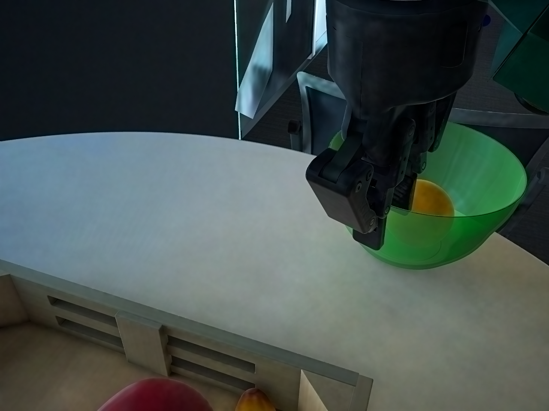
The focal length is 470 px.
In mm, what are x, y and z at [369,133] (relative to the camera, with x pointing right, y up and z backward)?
(48, 36, -236)

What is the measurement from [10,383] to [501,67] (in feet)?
1.06

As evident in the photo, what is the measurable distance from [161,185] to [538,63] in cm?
39.4

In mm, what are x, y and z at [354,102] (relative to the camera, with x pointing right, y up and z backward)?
(40, 51, -233)

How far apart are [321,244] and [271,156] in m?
0.15

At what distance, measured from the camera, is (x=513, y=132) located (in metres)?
0.81

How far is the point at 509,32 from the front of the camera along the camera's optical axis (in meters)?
0.16

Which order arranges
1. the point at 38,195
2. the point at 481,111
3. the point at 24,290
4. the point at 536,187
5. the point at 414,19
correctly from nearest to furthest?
the point at 414,19, the point at 24,290, the point at 38,195, the point at 481,111, the point at 536,187

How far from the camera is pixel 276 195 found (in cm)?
47.6

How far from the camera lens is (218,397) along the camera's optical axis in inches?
11.53

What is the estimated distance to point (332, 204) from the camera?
0.26 metres

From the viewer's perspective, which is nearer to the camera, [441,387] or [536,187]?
[441,387]

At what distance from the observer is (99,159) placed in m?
0.52

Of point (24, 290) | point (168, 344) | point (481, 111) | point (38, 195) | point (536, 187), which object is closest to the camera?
point (168, 344)

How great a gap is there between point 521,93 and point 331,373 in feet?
0.55

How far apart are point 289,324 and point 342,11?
0.732 ft

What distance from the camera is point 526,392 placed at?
1.003ft

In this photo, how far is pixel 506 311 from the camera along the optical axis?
1.183ft

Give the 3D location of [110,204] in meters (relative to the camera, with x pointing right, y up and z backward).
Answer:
(-0.160, 0.001, -0.458)

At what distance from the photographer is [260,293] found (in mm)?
370

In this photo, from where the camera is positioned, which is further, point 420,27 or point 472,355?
point 472,355

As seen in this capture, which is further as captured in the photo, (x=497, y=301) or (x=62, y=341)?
(x=497, y=301)

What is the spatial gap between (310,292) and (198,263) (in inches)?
3.83
